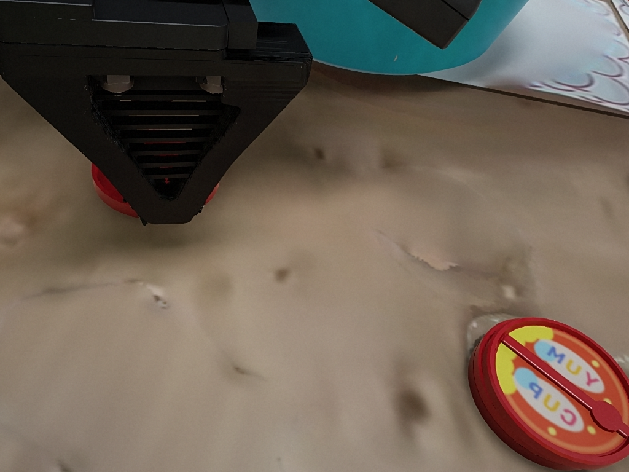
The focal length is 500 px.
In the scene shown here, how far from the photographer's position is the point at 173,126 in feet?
0.452

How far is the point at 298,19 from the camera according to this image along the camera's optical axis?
26.8 cm

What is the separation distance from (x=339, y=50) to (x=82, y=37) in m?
0.198

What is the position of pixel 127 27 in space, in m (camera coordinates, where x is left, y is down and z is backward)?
(0.037, -0.041, -0.100)

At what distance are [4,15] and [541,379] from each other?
0.169 metres

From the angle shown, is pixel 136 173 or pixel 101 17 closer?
pixel 101 17

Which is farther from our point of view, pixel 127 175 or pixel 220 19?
pixel 127 175

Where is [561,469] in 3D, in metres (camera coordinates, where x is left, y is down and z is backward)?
(-0.075, 0.071, -0.154)

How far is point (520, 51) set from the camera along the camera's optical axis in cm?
36.2

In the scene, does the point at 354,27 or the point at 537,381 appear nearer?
the point at 537,381

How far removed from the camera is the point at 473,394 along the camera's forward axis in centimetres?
16.5

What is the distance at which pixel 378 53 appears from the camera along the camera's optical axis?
0.276 m

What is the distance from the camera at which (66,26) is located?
97mm

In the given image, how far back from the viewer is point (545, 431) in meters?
0.148

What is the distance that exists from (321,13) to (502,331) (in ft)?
0.597

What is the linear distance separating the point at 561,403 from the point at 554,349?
0.020 meters

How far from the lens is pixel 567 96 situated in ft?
1.068
